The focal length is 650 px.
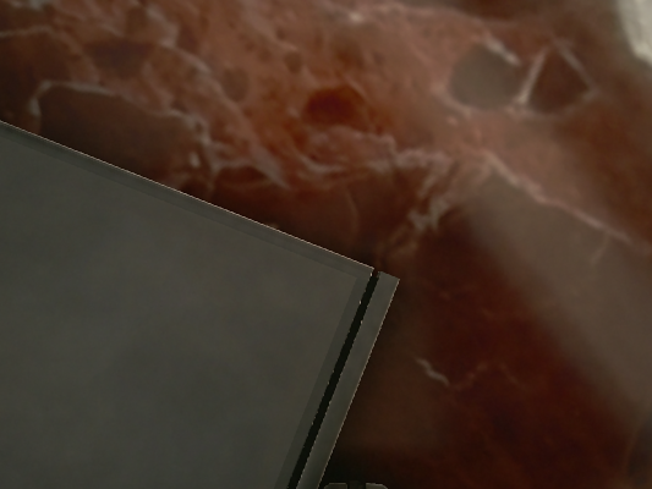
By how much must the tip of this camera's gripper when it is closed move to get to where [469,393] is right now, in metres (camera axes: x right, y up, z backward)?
(0.019, 0.018, -0.004)

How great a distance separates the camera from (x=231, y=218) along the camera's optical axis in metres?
0.081

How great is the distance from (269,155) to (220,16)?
0.025 m

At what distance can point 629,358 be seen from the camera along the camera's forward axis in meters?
0.102

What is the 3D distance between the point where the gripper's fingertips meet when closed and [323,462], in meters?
0.026

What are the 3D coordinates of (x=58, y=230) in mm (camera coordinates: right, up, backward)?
(-34, 2, -82)

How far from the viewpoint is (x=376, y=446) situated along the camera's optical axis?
0.341 feet

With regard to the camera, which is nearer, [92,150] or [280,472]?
[280,472]

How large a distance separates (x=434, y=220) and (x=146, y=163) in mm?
49

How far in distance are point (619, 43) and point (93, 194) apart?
3.35 inches

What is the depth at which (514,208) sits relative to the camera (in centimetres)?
10.5

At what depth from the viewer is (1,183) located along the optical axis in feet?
0.273

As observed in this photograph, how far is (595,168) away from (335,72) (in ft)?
0.149

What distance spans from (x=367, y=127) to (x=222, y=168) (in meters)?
0.025

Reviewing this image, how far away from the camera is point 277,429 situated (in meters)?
0.079

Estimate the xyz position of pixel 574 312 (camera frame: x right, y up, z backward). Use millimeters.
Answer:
(40, -11, -103)

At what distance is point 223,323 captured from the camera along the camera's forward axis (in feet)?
0.263

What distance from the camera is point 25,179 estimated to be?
0.273 feet

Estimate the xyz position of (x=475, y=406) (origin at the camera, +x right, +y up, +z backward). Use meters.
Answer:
(0.024, -0.026, -0.103)

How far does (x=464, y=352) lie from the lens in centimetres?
10.4

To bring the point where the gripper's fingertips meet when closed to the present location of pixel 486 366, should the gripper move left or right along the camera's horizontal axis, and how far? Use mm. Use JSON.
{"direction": "right", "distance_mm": 22}

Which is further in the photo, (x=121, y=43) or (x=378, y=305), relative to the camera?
(x=121, y=43)

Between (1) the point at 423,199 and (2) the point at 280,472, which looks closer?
(2) the point at 280,472

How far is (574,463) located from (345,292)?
5.2 cm
